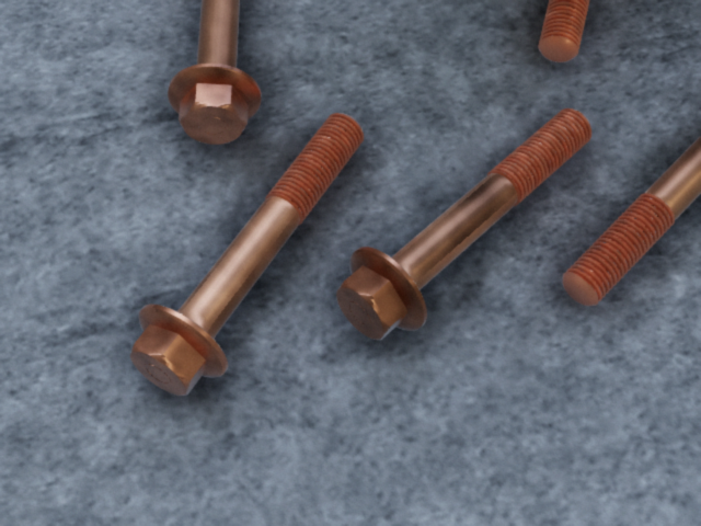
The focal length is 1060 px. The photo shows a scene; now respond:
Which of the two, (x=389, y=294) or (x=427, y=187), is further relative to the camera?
(x=427, y=187)

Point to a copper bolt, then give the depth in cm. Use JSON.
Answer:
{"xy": [561, 20], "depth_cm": 24.9}

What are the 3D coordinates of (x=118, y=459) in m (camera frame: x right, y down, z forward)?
(-0.046, 0.039, 0.208)

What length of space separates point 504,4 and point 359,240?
0.08 metres

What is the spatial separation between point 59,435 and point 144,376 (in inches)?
0.79

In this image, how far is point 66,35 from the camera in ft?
0.83

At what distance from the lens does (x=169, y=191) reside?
236mm

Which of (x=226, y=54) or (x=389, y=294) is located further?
(x=226, y=54)

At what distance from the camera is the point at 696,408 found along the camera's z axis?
22.1 centimetres

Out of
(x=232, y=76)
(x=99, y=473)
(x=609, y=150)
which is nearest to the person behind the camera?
(x=99, y=473)

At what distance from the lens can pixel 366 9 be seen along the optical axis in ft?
0.86

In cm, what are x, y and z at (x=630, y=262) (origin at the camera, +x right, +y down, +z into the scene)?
(6.0, 0.0, 22.6)

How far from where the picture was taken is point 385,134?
24.6cm

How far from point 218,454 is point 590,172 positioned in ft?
0.35

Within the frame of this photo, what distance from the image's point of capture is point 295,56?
0.836ft

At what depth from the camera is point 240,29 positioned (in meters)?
0.26

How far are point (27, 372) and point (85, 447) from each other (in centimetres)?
2.0

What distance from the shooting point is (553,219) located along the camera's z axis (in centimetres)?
23.9
